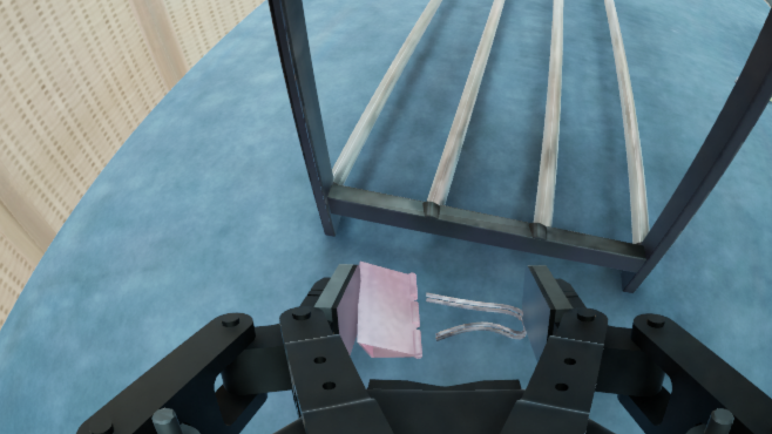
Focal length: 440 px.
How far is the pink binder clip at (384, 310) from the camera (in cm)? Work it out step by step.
Physical size ~ 2.2 cm
Opposite edges: (357, 310), (418, 310)
Size in pixels = 418 - 357 = 61 px
Depth = focal length * physical size / size in pixels = 440 * 2.2 / 61 = 15.9 cm
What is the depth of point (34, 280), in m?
0.230
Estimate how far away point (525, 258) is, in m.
0.250
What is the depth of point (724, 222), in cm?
26.5
